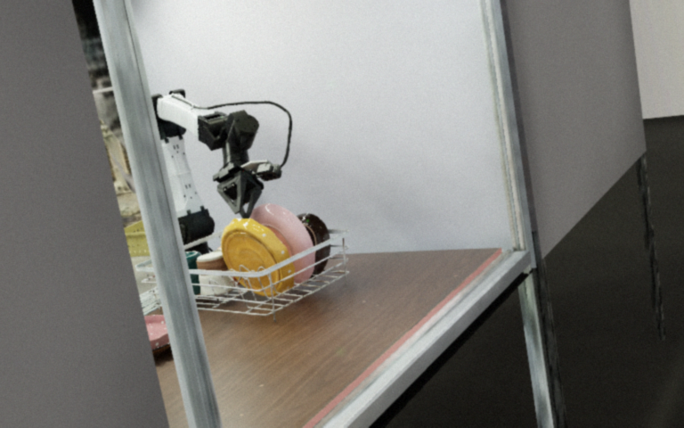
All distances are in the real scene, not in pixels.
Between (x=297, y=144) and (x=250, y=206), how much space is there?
0.443 meters

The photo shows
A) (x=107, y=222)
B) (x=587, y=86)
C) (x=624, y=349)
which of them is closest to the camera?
(x=107, y=222)

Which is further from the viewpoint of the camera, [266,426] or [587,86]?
[587,86]

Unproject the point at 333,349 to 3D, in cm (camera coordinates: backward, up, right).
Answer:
(-174.2, -24.5, -1.5)

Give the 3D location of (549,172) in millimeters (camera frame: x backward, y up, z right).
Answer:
(-2389, 102, 515)

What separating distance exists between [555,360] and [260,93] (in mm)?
1000

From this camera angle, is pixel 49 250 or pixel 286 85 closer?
pixel 49 250

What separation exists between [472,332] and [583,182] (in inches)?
34.98

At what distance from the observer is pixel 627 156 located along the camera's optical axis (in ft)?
10.196

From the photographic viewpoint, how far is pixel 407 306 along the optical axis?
191.1 centimetres

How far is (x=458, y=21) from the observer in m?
2.196

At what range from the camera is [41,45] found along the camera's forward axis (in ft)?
3.168

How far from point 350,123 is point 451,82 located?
0.289 metres

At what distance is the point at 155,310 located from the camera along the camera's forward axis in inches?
87.14

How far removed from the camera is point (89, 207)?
101.2 cm

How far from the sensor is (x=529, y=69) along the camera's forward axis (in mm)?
2294

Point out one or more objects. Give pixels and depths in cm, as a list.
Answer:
- white wire dish rack (261, 273): 191.0 cm

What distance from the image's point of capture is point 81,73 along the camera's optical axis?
1.012 meters
